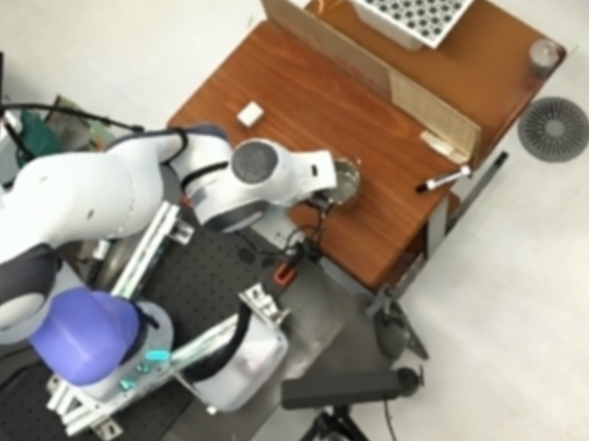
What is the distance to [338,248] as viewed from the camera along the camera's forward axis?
1.530 m

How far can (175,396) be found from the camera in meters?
1.519

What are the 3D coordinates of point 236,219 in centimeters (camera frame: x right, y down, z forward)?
(-8.6, -0.3, 115.0)

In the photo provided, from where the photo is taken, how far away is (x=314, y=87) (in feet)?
5.386

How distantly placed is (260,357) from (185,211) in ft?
1.351

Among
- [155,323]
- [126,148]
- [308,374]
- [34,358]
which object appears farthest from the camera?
[308,374]

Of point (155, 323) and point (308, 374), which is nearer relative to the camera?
point (155, 323)

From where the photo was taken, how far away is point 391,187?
1.546 metres

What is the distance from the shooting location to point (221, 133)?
1.193 m

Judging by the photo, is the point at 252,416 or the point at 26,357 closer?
the point at 252,416

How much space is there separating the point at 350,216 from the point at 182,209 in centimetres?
36.7

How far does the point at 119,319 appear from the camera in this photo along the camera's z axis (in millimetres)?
1265

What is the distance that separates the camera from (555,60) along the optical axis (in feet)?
5.351

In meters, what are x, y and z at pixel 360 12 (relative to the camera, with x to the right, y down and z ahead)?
(0.163, -0.510, 1.756)

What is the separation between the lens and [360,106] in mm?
1610

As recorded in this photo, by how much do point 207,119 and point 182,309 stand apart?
1.390ft

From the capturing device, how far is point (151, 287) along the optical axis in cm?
158.8

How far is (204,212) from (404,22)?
771 millimetres

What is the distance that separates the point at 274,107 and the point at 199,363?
57.1 cm

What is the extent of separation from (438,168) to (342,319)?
377 millimetres

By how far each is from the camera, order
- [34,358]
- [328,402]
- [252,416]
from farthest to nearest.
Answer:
[34,358] → [252,416] → [328,402]

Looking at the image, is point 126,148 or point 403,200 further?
point 403,200

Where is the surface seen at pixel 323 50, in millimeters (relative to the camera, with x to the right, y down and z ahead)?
(66, -386, 1636)
